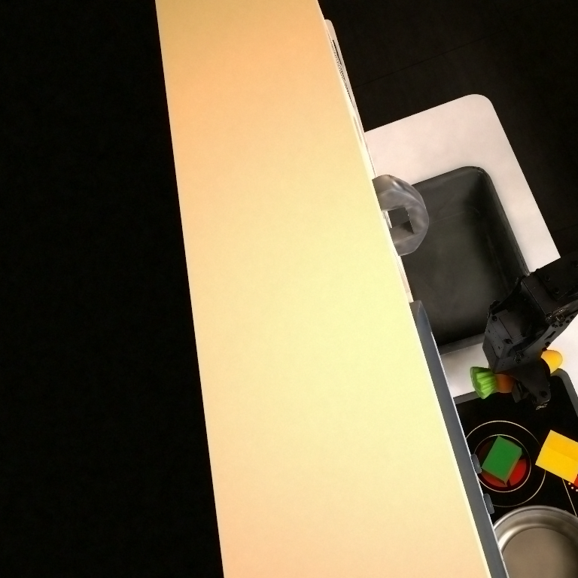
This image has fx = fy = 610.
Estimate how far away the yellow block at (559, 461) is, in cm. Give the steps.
True size ≈ 4.0 cm
Edges: (553, 474), (570, 438)
Size in the image = √((570 − 553)² + (474 − 438)²) = 40 px
Depth = focal length × true size ÷ size in the image = 610 × 4.0 ÷ 40 = 61.0 cm
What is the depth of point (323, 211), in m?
0.378
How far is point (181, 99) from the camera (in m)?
0.453
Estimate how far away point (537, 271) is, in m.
0.457
